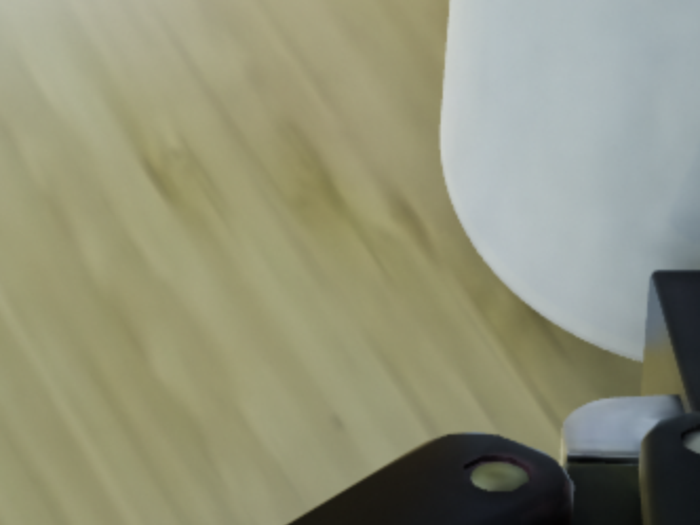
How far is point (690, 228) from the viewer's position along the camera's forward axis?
16.5 centimetres

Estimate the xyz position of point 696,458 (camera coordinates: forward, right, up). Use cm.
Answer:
(12.2, 2.8, -1.6)

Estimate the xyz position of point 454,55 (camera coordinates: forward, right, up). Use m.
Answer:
(0.184, 0.013, 0.025)

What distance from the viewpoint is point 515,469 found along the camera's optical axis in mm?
122

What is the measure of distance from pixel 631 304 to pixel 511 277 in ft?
0.062

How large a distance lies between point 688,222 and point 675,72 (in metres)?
0.024

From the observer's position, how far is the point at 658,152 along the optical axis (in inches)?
6.17

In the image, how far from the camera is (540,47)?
157 millimetres

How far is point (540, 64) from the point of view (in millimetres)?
159

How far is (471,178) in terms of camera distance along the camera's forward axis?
0.191m

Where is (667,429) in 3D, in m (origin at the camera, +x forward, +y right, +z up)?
(0.127, 0.027, -0.014)

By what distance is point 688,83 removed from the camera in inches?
5.77

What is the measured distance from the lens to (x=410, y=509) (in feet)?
0.382

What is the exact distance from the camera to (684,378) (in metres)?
0.143
